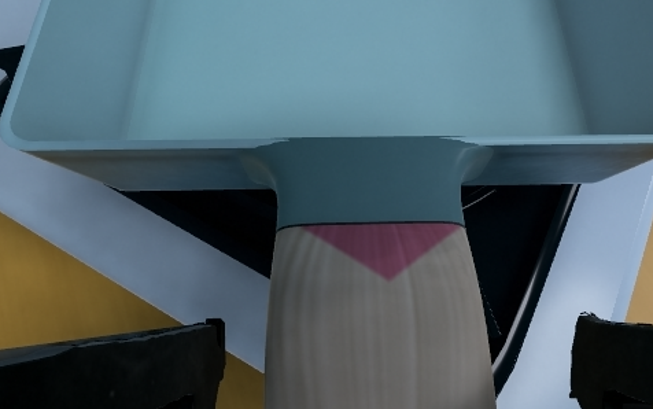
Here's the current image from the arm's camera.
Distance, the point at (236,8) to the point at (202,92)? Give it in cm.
3.6 cm
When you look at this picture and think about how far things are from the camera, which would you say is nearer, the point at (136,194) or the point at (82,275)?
The point at (136,194)
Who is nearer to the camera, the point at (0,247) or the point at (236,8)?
The point at (236,8)
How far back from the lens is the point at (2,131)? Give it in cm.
9.5 cm
